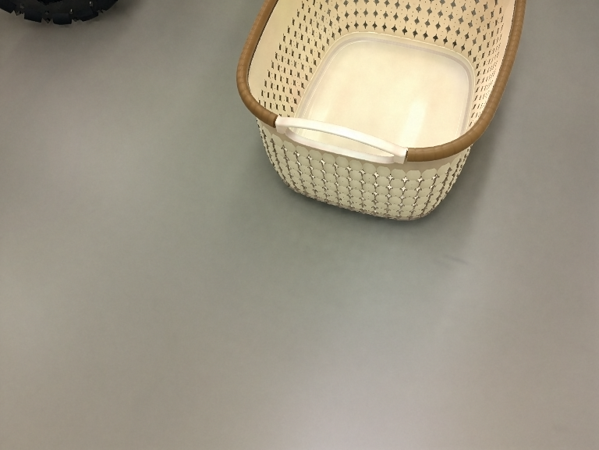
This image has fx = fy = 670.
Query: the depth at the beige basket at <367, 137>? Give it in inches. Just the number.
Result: 21.1
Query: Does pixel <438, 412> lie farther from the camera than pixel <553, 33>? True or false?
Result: False.
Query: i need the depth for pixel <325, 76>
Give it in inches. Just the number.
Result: 31.0
